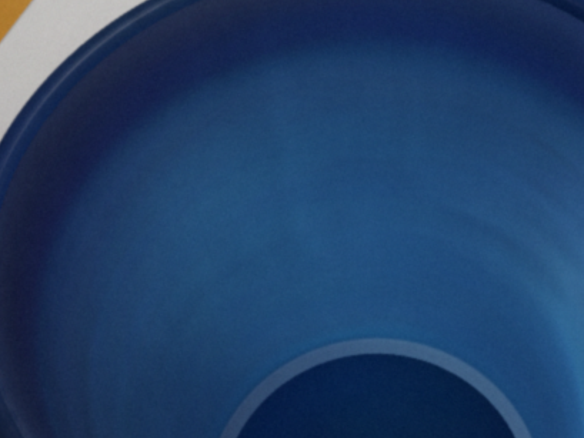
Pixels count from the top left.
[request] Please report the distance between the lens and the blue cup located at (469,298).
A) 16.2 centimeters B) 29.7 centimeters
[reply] A) 16.2 centimeters
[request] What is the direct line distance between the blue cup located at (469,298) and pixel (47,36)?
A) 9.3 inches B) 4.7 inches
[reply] B) 4.7 inches
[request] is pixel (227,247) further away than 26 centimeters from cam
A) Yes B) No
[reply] B) No
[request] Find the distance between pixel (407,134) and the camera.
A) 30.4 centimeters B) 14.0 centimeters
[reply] B) 14.0 centimeters
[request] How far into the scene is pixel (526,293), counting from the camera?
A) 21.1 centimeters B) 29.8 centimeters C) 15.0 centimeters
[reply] C) 15.0 centimeters
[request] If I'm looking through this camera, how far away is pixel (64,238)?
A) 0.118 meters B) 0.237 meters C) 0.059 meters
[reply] A) 0.118 meters
